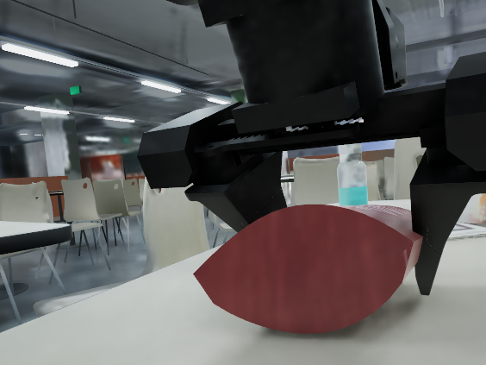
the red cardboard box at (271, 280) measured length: 8.5 cm
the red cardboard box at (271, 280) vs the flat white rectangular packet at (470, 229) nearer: the red cardboard box
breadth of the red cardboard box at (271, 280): 5.3 cm
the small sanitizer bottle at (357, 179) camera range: 47.4 cm
